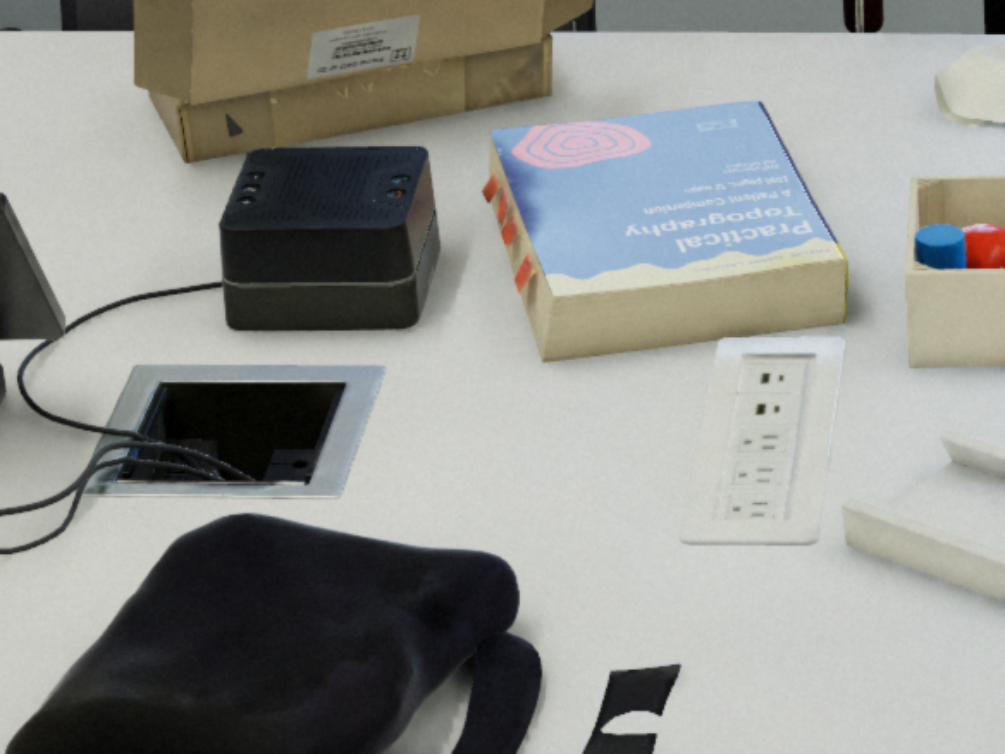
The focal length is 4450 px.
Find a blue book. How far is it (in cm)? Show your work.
Pixel: (623, 267)
Opposite edges: (506, 247), (818, 207)
Size in pixels = sqrt((818 - 506)**2 + (247 - 207)**2) = 315 px
Physical size ~ 19.9 cm
Depth = focal length * physical size / size in pixels = 4450 * 19.9 / 315 = 281.1 cm
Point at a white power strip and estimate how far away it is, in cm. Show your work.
Pixel: (773, 451)
Opposite edges: (698, 432), (832, 451)
Size in pixels = sqrt((832 - 698)**2 + (451 - 432)**2) = 135 px
Physical size ~ 8.1 cm
Depth = focal length * physical size / size in pixels = 4450 * 8.1 / 135 = 267.0 cm
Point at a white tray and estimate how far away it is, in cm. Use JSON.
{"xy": [950, 503], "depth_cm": 247.6}
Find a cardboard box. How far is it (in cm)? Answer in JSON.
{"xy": [444, 28], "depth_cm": 297.7}
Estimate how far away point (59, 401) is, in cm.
270.1
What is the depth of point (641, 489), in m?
2.54
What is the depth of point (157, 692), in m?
2.27
